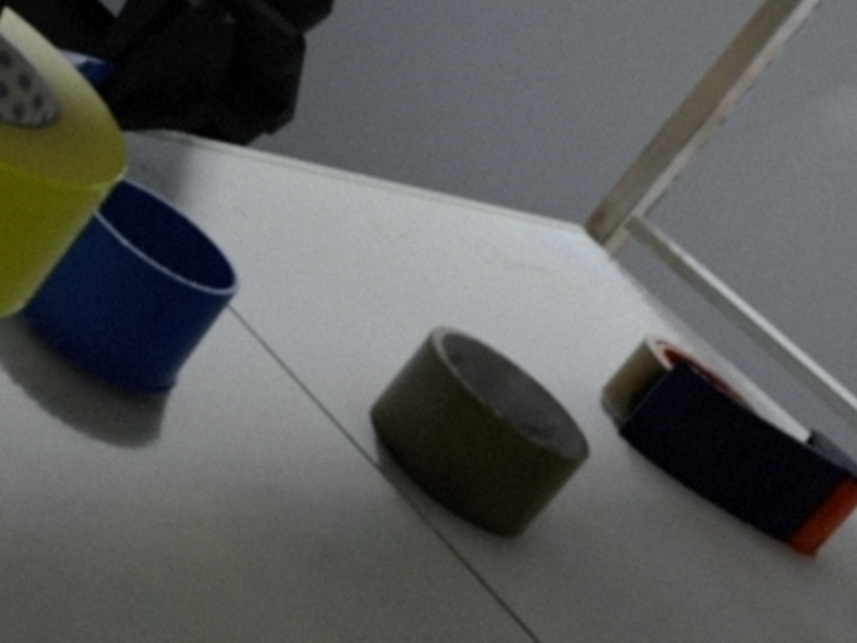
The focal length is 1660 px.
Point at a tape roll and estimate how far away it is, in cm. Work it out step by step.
Location: (465, 456)
Endpoints: (399, 368), (554, 497)
Size in the image = √((554 − 399)² + (497 − 368)²) = 202 px
Real size ≈ 8.5 cm
Distance = focal length × real size ÷ size in the image = 1660 × 8.5 ÷ 202 = 69.9 cm
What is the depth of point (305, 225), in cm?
93.0
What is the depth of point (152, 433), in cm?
59.9
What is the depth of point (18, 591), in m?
0.466
